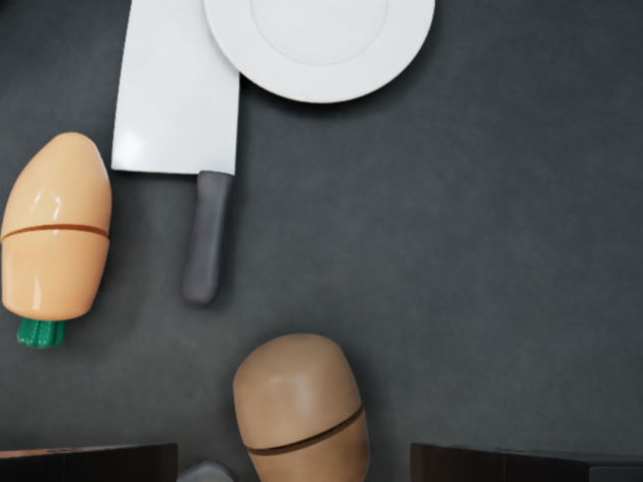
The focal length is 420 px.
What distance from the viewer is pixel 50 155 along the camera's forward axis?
0.503 ft

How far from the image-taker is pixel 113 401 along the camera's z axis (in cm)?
17.8

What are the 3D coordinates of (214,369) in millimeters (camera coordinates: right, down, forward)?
(-46, 55, 180)

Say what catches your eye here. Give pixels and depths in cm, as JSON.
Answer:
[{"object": "toy carrot", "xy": [71, 205], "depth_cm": 15.1}, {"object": "white rectangular kitchen utensil", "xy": [166, 72], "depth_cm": 18.3}]

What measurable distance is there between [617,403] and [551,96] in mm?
136

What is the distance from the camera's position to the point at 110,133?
18.6 centimetres

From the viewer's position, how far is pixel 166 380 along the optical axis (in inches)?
7.05

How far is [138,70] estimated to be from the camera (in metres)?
0.182

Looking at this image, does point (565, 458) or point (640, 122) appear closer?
point (565, 458)

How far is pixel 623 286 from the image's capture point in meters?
0.188

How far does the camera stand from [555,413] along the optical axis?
18.3cm

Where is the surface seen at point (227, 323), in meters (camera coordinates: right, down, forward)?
(-0.041, 0.036, 0.181)

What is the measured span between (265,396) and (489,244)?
4.53 inches

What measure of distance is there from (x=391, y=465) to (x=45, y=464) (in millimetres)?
146

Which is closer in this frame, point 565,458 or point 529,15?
point 565,458

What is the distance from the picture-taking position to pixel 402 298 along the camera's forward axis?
0.184 m

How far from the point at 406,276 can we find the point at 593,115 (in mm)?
111
